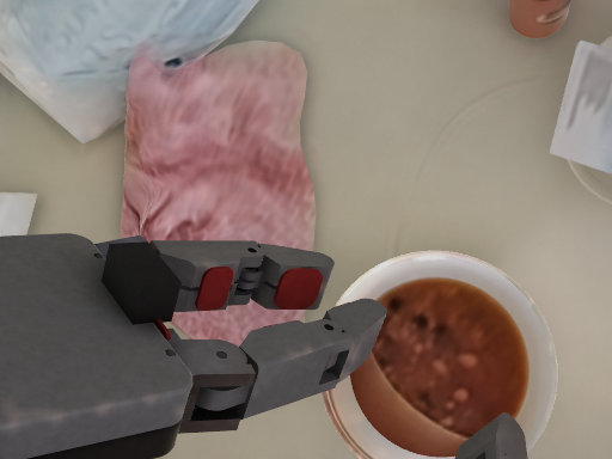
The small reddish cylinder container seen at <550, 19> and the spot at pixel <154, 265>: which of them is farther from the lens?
The small reddish cylinder container seen at <550, 19>
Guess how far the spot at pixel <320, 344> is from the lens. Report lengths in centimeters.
~43.0 centimeters
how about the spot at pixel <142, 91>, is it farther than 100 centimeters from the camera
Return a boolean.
False
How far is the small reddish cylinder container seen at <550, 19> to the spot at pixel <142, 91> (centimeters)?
~30.3 centimeters
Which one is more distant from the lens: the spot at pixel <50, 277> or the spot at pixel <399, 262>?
The spot at pixel <399, 262>
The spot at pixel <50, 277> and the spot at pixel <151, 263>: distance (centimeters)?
~5.3 centimeters
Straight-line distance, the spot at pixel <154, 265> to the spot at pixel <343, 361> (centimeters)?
~12.7 centimeters
